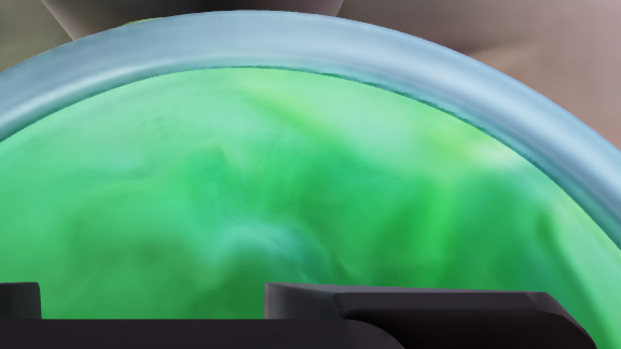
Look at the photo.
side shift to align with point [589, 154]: 4.0 in right
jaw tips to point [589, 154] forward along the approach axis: 2.3 in
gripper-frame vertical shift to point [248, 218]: 1.4 in down
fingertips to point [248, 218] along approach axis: 6.9 in
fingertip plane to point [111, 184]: 4.5 in
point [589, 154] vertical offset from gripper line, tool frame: 0.7 in up
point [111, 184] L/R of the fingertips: left
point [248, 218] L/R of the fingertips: right
